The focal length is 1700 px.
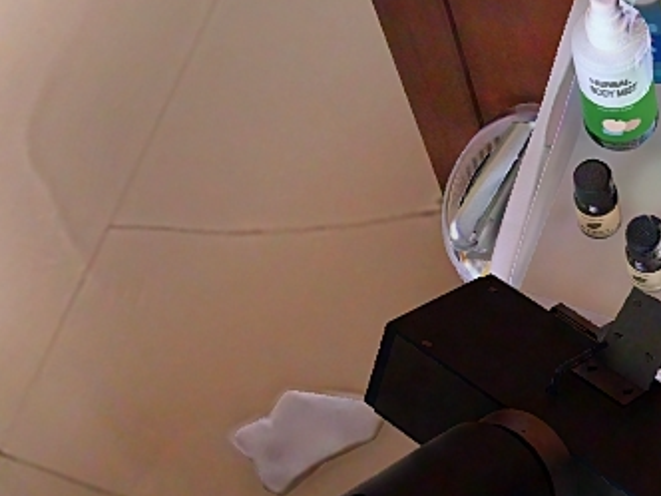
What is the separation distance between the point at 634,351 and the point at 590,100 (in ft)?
0.73

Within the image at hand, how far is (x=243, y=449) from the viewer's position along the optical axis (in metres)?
1.30

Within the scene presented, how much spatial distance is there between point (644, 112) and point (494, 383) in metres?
0.27

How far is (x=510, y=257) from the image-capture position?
0.89 meters

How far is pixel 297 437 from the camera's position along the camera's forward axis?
51.15 inches

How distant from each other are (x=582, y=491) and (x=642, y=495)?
2.5 centimetres

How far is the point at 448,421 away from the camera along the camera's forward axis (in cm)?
69.4

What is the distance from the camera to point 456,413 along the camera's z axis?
27.17 inches

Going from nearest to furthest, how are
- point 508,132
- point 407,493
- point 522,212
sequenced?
point 407,493 → point 522,212 → point 508,132

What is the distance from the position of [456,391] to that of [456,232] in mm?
417

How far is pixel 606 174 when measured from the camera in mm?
869

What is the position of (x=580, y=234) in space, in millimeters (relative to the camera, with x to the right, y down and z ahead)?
(136, -8, 921)

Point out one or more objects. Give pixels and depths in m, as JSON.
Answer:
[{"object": "white scrap", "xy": [299, 423], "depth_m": 1.303}]

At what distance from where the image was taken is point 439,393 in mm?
693

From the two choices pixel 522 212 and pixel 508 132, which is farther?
pixel 508 132

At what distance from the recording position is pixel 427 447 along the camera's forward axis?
0.64 meters

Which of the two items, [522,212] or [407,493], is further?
[522,212]

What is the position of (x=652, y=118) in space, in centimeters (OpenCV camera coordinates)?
(17.5, -7.0, 91.6)
